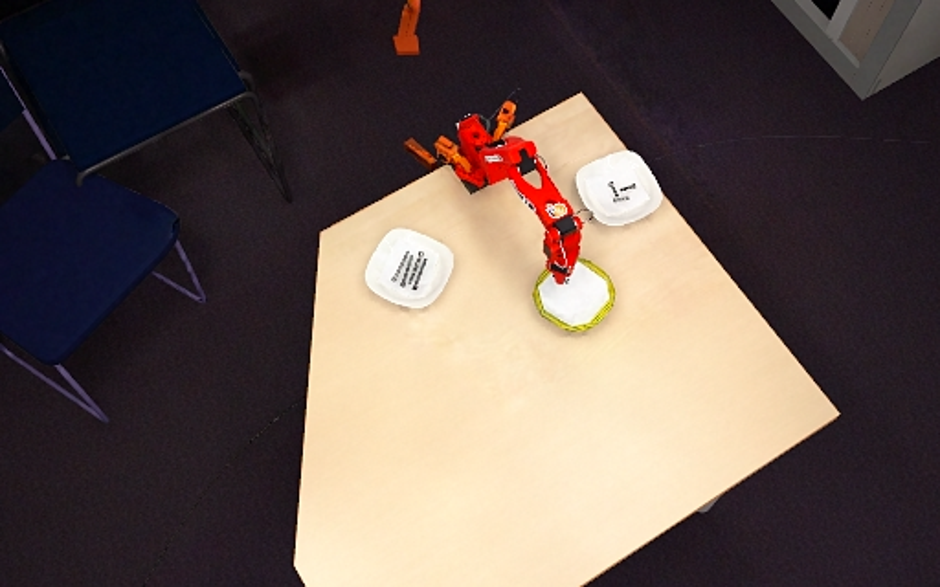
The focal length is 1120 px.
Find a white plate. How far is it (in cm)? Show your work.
Position in the image: (649, 180)
Opposite edges: (585, 205), (651, 172)
Apparent size = √((651 − 585)² + (205 − 172)²) = 74 px
True size ≈ 14.8 cm
Distance from the camera = focal length × true size / apparent size = 1120 × 14.8 / 74 = 224.0 cm
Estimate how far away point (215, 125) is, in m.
3.06
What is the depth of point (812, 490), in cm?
266.3
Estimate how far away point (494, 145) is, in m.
2.03
